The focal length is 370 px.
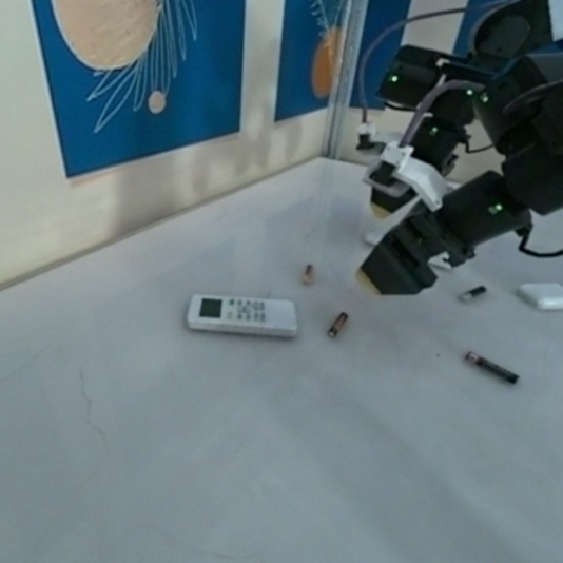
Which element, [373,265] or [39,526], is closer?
[39,526]

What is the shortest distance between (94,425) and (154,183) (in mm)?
460

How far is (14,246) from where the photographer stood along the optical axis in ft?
1.480

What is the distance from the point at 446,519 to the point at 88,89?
61.6 cm

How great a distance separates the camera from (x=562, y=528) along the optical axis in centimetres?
34.5

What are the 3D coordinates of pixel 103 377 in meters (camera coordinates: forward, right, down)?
(0.361, -0.197, 0.102)

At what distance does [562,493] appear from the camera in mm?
368

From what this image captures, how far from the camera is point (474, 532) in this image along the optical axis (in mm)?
327

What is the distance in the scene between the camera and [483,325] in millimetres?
535

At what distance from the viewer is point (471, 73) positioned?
1.736 feet

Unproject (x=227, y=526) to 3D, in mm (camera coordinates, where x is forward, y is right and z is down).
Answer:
(283, -49, 178)

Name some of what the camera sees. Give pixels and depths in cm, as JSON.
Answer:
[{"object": "white remote control", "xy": [202, 312], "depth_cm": 44.8}]

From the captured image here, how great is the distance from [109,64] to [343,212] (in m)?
0.509

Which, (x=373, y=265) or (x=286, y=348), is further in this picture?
(x=286, y=348)

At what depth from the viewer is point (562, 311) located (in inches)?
22.90

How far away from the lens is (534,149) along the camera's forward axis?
0.361m

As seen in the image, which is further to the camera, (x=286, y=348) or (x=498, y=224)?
(x=286, y=348)

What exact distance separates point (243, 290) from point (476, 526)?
318mm
